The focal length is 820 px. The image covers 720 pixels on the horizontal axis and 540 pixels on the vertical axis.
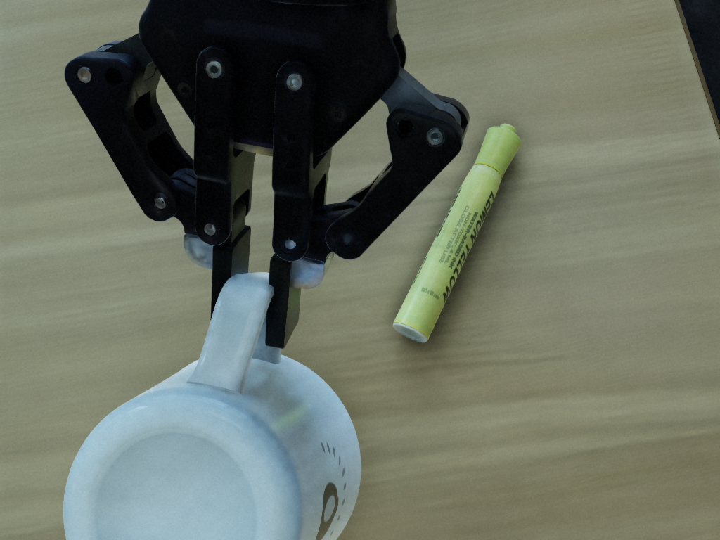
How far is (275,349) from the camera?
1.061ft

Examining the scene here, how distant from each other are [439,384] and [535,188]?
0.114m

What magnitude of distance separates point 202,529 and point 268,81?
14.0 cm

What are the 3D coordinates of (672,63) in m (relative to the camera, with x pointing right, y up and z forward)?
(0.168, 0.111, 0.437)

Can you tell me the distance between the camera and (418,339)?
0.391 m

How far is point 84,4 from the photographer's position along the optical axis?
47.7cm

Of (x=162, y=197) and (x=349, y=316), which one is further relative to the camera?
(x=349, y=316)

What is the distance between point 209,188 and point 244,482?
0.316ft

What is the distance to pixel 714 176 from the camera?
0.414 m

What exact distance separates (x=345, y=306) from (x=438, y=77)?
138 millimetres

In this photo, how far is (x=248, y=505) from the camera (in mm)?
250

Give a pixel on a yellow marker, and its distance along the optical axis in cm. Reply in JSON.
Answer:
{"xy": [444, 273], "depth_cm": 38.7}

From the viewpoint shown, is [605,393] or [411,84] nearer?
[411,84]

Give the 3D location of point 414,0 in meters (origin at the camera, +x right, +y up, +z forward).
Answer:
(0.031, 0.153, 0.462)

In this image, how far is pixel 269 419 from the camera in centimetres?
26.2

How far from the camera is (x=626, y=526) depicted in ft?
1.182

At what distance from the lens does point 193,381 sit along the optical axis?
26.5 centimetres
